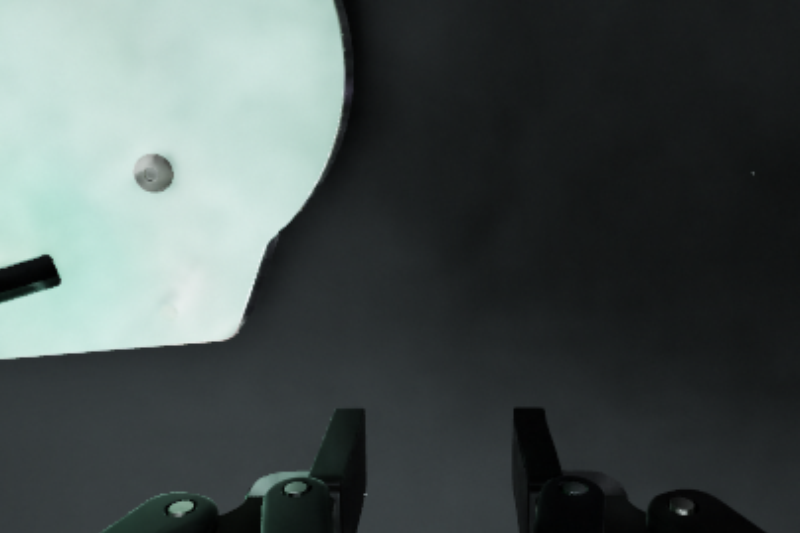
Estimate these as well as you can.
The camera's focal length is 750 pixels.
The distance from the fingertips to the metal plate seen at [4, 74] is 174 millimeters.
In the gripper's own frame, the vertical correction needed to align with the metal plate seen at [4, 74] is 92 millimeters up.
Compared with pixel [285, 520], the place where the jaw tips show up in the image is higher.
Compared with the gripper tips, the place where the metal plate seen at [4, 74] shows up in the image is higher.
